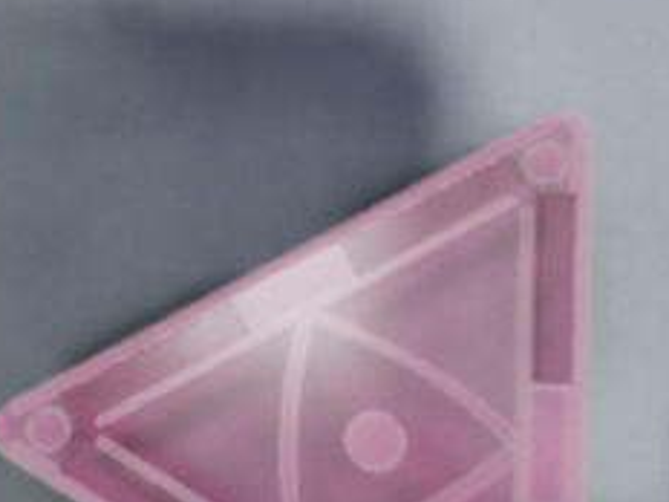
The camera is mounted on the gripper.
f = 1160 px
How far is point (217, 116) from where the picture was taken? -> about 0.128 meters
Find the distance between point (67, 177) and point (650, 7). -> about 0.068 meters
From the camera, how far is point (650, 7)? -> about 0.134 meters
